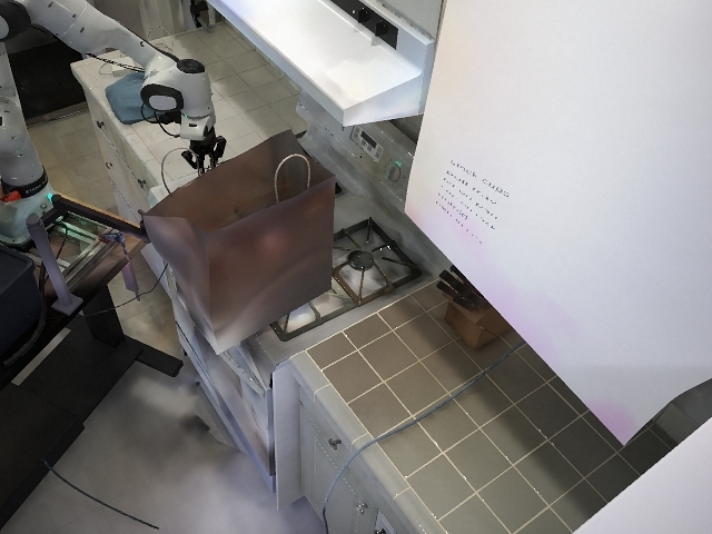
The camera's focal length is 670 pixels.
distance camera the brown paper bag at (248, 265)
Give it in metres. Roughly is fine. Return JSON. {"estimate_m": 1.5}
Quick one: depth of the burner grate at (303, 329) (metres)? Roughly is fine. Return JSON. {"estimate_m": 1.7}
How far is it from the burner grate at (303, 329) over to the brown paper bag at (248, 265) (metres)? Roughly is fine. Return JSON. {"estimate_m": 0.3}
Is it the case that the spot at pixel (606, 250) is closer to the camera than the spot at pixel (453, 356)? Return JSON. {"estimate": true}
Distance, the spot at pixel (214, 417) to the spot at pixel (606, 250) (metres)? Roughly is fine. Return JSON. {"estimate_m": 1.9}
